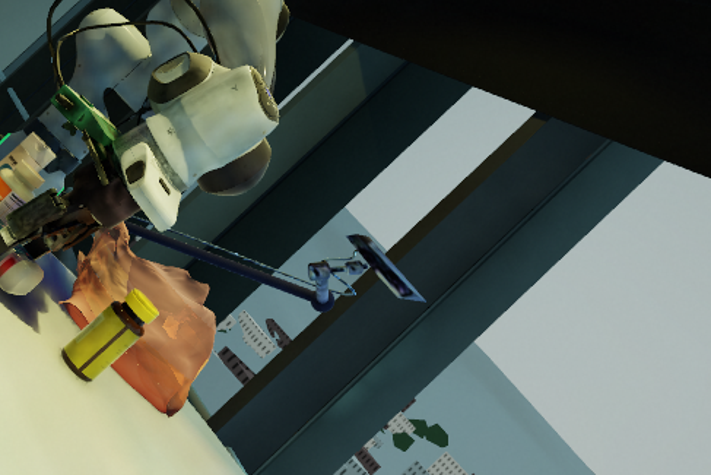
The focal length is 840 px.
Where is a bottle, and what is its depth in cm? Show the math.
Position in the image: (127, 329)
Endpoints: (71, 370), (134, 312)
Span in the image = sqrt((134 - 71)^2 + (370 - 312)^2) = 86 px
Real span: about 8.9 cm
Distance = focal length * real span / span in the image = 840 * 8.9 / 86 = 86.9 cm
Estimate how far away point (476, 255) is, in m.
2.172
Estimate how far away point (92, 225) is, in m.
0.984
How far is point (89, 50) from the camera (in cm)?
153.4
